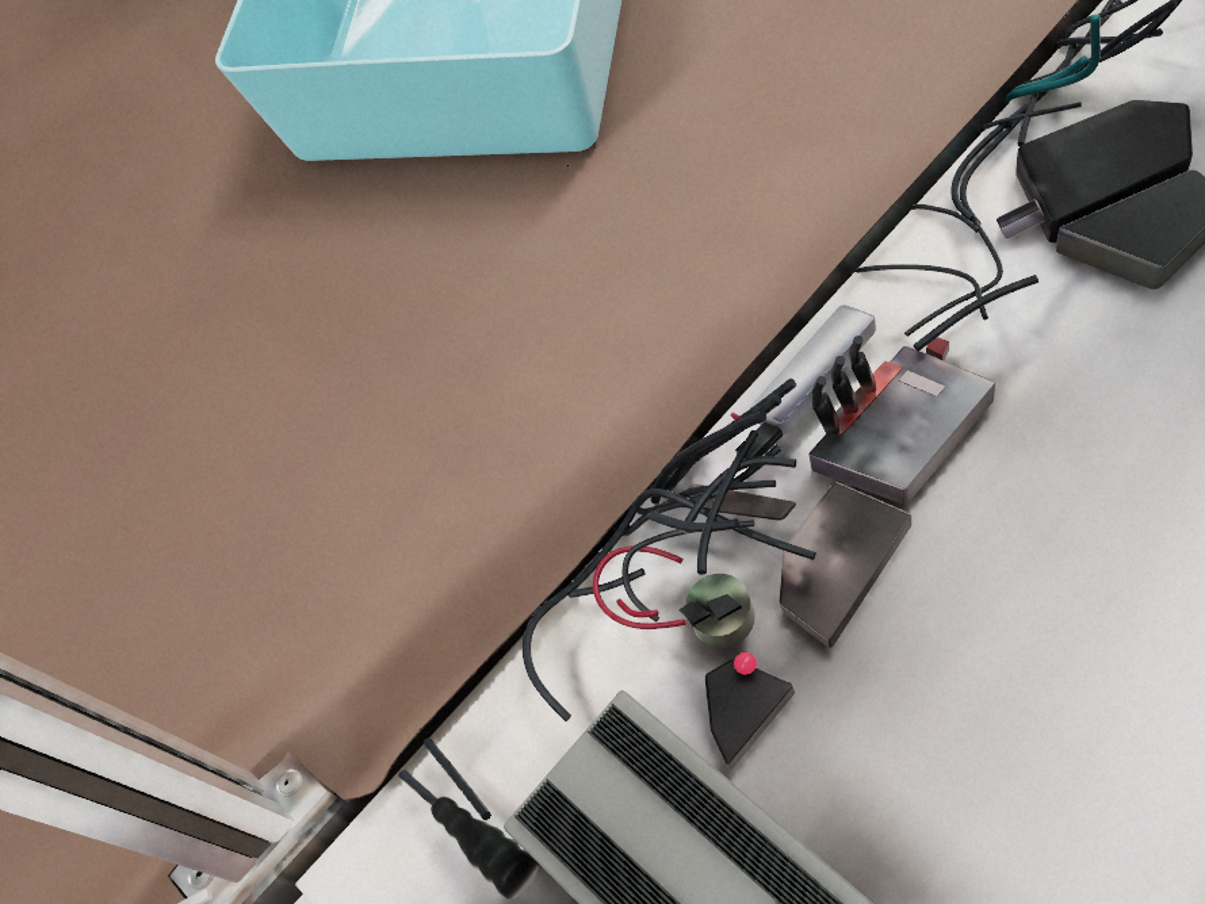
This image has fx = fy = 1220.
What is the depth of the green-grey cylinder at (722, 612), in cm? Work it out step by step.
Actual size ≈ 4.0 cm
Endpoints: (698, 580), (743, 640)
Size in pixels = √((743 − 698)² + (640 − 580)²) = 75 px
Distance = focal length × actual size / size in pixels = 1220 × 4.0 / 75 = 65.1 cm
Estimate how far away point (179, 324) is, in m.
0.819
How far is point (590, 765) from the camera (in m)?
0.575
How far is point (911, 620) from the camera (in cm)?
64.7
